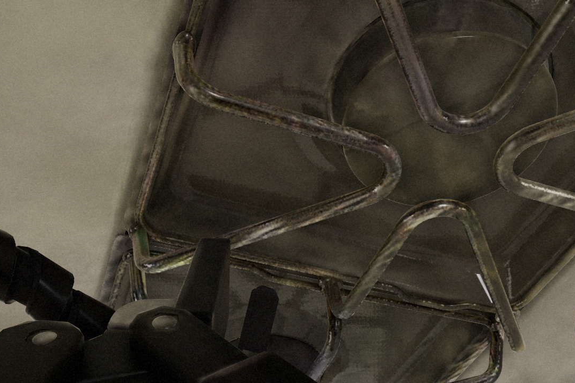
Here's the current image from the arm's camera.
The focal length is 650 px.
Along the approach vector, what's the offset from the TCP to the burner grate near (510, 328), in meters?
Around 0.124 m forward.
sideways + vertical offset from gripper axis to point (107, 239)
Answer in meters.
In gripper coordinates, pointing the fingers straight at point (107, 239) calls for a shift of 0.116 m to the left and 0.053 m down.
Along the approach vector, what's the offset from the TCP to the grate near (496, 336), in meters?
Around 0.163 m forward.
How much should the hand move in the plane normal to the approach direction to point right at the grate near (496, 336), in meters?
Go 0.088 m to the right and 0.123 m down.
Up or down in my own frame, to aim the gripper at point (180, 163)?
For pointing at point (180, 163), the required vertical shift in the gripper's frame is down.
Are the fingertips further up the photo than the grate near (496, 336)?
Yes.
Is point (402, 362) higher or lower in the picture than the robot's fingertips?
Point (402, 362) is lower in the picture.
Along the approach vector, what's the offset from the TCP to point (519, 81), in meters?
Around 0.066 m forward.
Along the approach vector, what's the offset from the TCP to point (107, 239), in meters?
Around 0.136 m forward.
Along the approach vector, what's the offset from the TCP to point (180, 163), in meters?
Around 0.146 m forward.
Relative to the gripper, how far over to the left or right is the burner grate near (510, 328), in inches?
Estimate: 3.2 in to the right.
